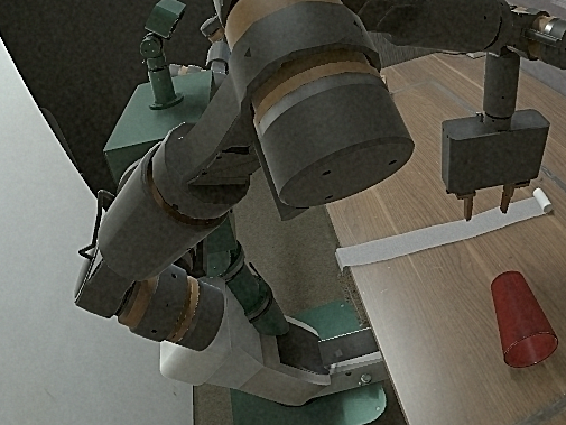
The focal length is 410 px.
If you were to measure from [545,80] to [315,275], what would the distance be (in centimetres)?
133.5

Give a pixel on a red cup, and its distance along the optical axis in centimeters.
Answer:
[532,333], 44.7 centimeters

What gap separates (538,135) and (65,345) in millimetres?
1172

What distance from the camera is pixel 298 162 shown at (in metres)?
0.16

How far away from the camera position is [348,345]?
45.50 inches

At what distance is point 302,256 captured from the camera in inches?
82.25

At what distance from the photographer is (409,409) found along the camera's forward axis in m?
0.52

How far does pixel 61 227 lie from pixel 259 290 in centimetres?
66.3

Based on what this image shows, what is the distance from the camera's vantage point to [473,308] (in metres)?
0.60

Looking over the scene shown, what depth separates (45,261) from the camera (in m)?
1.04

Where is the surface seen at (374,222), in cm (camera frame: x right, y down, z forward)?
(18.7, 2.1, 82.7)

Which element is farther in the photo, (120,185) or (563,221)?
(563,221)

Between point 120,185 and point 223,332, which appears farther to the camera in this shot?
point 223,332

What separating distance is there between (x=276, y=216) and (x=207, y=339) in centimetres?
194.9

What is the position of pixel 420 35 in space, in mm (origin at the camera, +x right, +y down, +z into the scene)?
(93, -122, 254)

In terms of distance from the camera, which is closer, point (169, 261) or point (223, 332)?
point (169, 261)

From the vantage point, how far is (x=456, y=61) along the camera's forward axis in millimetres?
1281

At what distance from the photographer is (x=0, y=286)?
835 mm

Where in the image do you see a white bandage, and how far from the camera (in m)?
(387, 246), 0.765 m
